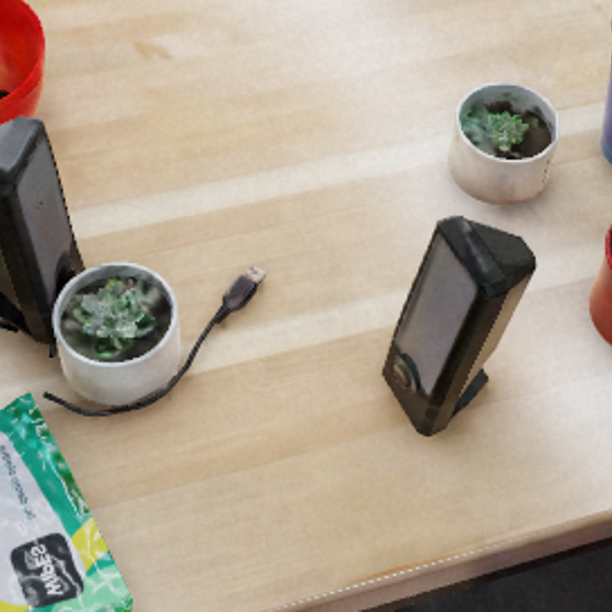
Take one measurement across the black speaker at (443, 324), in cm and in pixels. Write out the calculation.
Actual size ≈ 6.7 cm
Opposite edges: (403, 308), (497, 346)
Apparent size = √((497 - 403)² + (346 - 308)²) = 101 px
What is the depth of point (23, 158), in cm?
80.7
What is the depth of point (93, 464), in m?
0.877
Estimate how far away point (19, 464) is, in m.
0.851
